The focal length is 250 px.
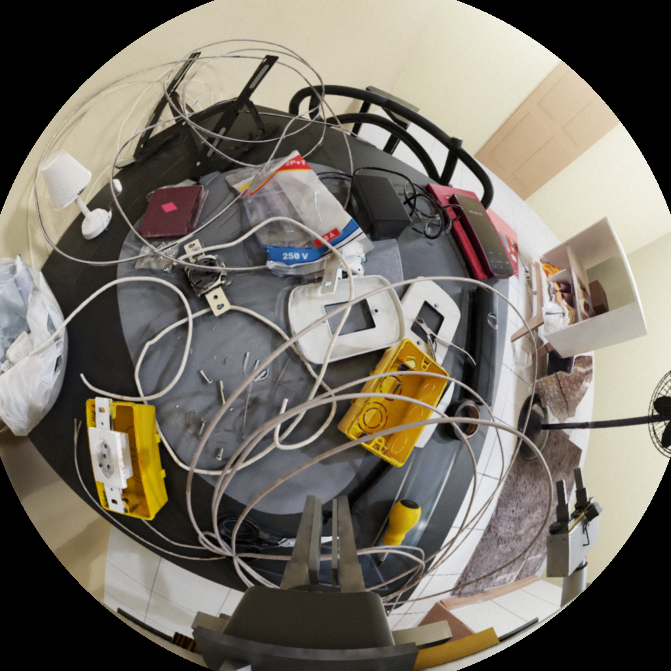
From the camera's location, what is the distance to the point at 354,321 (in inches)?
10.34

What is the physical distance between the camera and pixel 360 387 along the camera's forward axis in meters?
0.25

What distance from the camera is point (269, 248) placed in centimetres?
23.8

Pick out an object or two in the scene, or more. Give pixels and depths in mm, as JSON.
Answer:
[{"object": "grey wire coil", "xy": [290, 413], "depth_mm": 146}, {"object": "black folding stand", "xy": [146, 144], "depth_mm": 229}, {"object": "black power adapter", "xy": [373, 193], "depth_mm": 270}, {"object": "dark red small box", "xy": [160, 223], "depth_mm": 213}, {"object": "scissors", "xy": [274, 542], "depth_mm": 178}, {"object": "yellow stubby screwdriver", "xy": [401, 512], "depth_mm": 200}]

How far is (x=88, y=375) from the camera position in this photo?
17.1cm

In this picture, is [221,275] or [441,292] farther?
[441,292]

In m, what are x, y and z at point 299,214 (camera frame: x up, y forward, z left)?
(0.140, 0.260, 0.041)

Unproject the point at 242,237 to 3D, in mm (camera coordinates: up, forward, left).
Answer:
(105, 235, 99)

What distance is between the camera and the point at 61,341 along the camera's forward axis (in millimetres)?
138

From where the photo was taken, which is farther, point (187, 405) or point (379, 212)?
point (379, 212)

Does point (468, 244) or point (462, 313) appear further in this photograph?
point (468, 244)

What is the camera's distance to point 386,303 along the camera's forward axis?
0.903 feet

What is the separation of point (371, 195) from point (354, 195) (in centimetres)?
3.2

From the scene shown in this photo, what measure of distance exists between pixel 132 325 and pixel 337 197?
0.982 feet

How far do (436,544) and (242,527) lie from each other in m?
0.25

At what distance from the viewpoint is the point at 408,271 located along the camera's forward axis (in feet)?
0.99

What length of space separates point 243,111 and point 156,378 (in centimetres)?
39.0

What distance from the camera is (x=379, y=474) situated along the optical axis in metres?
0.22
